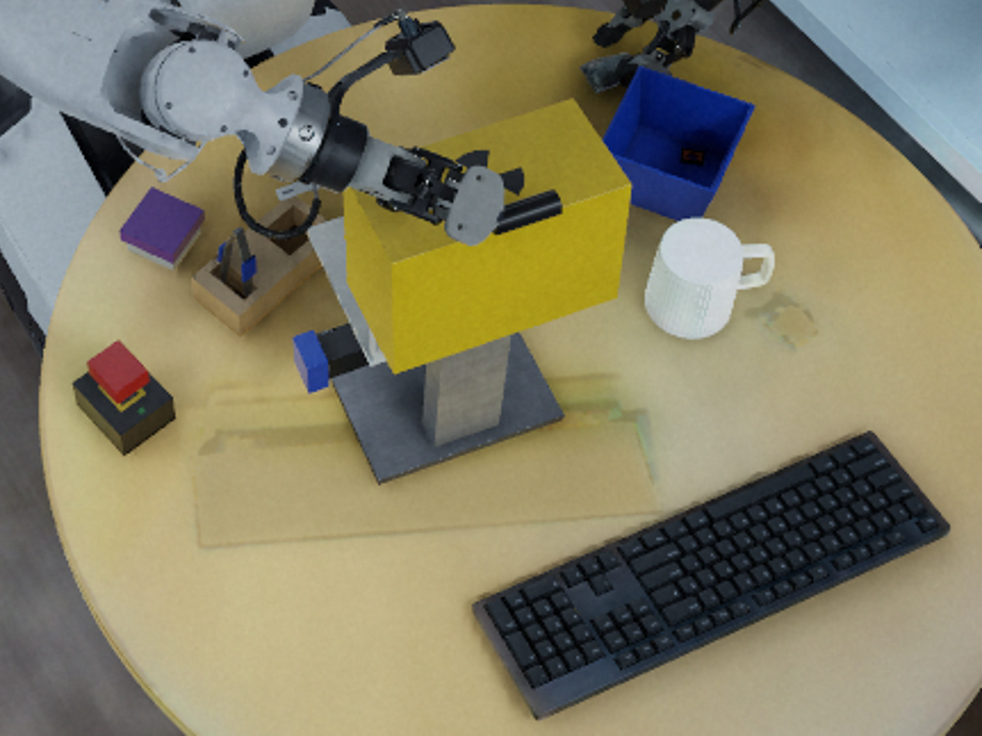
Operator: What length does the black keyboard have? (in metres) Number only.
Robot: 0.44
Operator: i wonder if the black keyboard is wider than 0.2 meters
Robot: no
